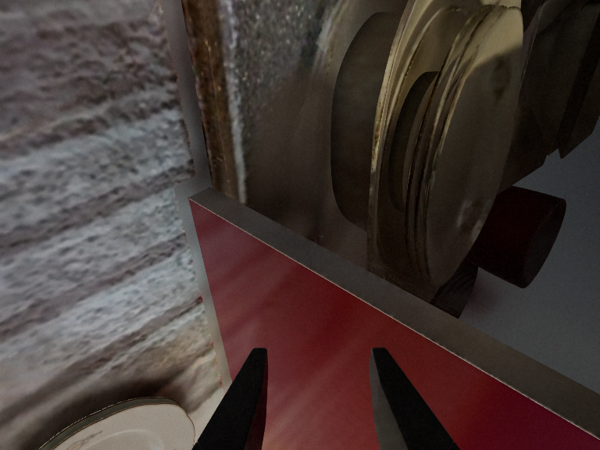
- What lateral correction lines the TCP up with the beige plate at <445, 216>, in cm? Positive means right.
= 12.0
- Which is closer to the gripper's fingertips, pixel <341, 175> or pixel <531, 58>?
= pixel <341, 175>
- Operator question: is pixel <575, 141> on the right of the gripper? Write 1 for yes and 0 for no.
= 1
- If the hand keeps moving straight where it points, how far until the fingertips are level with the beige plate at <445, 216>, in cm?
= 22.8
- how far do the fingers have to go forward to get to pixel <575, 141>
In cm, please.
= 32.6
